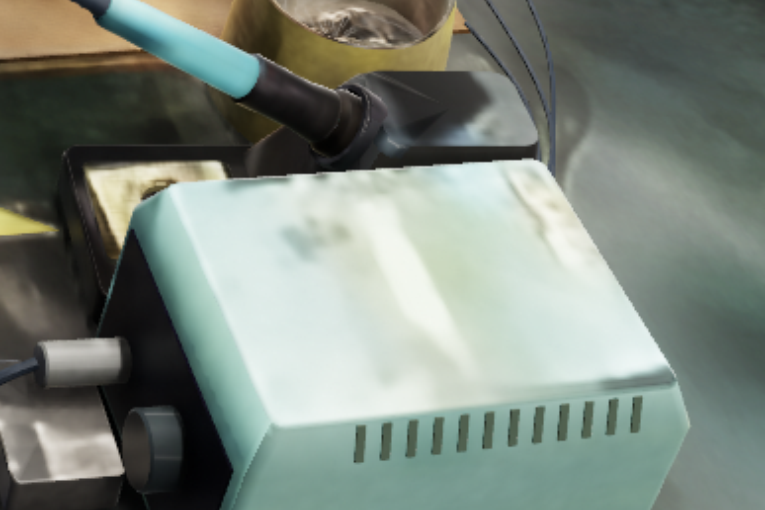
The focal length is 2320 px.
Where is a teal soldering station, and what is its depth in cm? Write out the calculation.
Location: (497, 402)
Opposite edges: (112, 414), (655, 343)
Apparent size = √((655 − 112)² + (414 − 343)²) = 548 px
True size ≈ 18.5 cm
Distance from the camera = focal length × true size ÷ apparent size = 2320 × 18.5 ÷ 548 = 78.3 cm
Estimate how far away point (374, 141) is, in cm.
85.5
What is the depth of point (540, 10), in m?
1.064
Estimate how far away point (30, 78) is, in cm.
96.4
